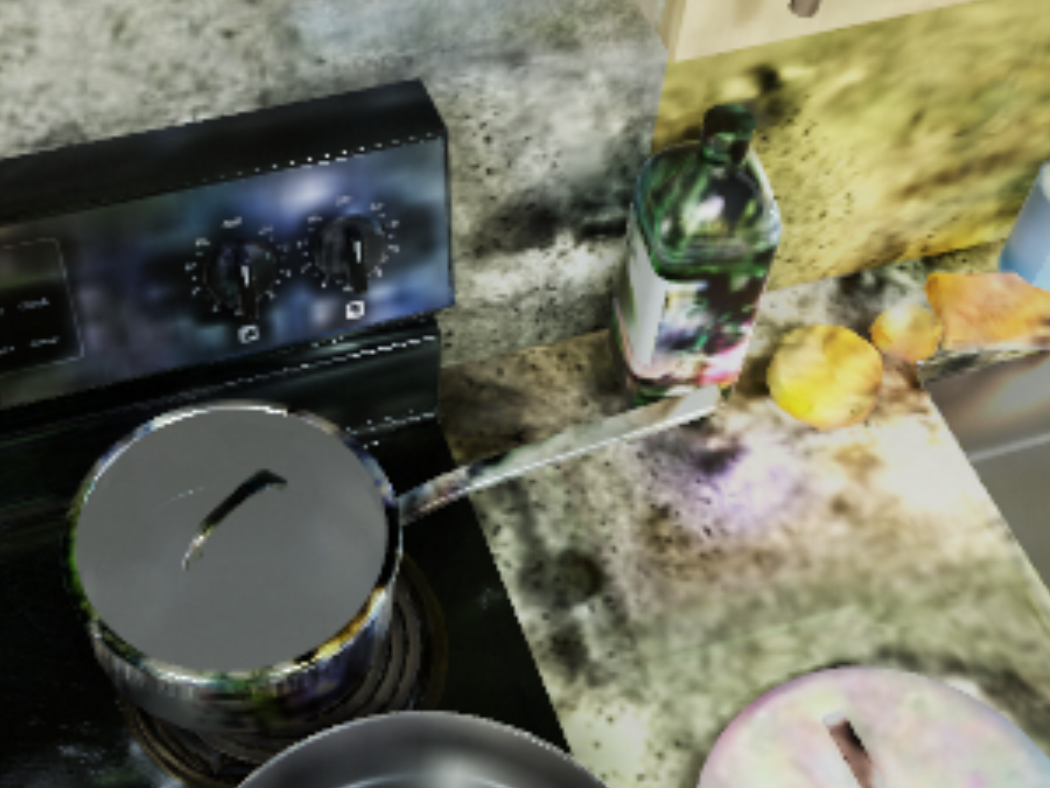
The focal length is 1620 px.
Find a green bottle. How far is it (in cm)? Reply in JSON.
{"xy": [715, 222], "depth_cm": 114.5}
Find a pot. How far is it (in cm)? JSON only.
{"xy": [299, 698], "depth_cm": 104.8}
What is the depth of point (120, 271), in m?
1.009
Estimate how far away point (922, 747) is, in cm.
115.1
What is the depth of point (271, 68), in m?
1.024
